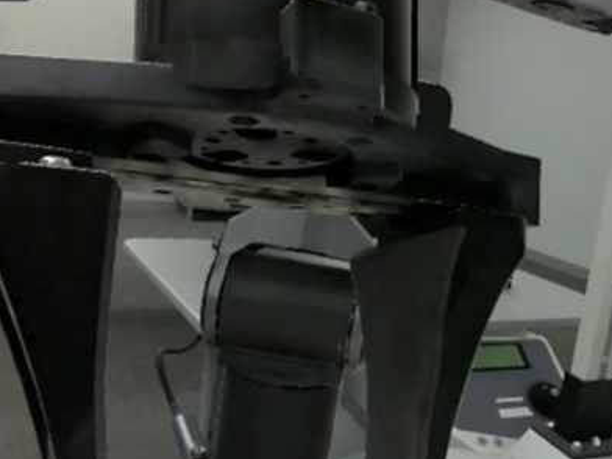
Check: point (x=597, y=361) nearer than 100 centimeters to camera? Yep
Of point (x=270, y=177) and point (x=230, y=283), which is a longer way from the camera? Point (x=230, y=283)
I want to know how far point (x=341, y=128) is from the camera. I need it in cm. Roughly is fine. ~16 centimeters
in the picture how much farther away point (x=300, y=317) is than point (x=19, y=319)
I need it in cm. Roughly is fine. ~31 centimeters
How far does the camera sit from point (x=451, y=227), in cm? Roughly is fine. ~17 centimeters
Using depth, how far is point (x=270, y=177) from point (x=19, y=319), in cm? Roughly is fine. ~8 centimeters
